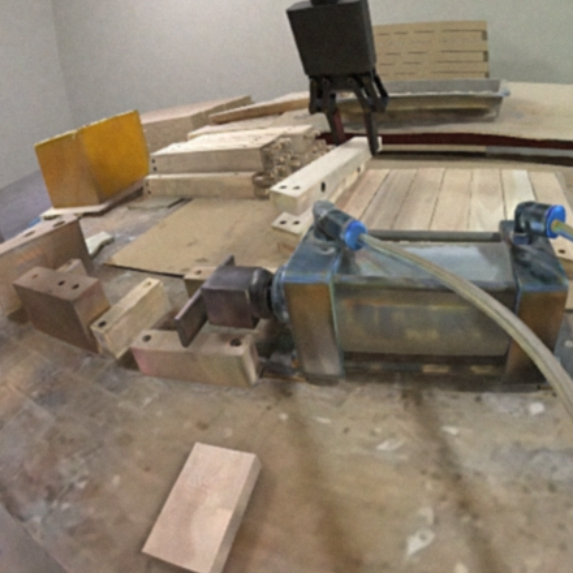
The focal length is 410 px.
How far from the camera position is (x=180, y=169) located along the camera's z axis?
2.457 feet

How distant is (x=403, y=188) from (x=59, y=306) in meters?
0.47

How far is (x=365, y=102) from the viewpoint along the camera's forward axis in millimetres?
484

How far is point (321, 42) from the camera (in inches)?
17.05

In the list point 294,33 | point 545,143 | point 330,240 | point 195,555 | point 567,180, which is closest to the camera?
point 195,555

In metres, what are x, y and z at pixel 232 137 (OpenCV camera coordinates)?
(-0.111, -0.286, 0.760)

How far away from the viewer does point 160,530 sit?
0.21 meters

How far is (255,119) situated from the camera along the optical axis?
1002mm

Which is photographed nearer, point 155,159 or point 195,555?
point 195,555

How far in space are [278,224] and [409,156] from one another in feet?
1.38

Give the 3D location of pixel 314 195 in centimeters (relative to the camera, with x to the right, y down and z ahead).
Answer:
(2.8, -9.3, 41.5)

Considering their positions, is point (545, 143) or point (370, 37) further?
point (545, 143)

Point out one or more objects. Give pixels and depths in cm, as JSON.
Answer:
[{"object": "pale wooden slat", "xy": [301, 186], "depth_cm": 40.7}, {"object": "small pale wooden block", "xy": [199, 491], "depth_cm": 23.3}, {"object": "yellow wooden box", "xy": [98, 149], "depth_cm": 79.3}]

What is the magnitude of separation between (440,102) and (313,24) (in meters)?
0.34

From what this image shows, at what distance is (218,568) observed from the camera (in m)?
0.19

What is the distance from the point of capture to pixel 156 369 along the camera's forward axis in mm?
345

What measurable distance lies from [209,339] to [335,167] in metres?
0.25

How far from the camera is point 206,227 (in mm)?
612
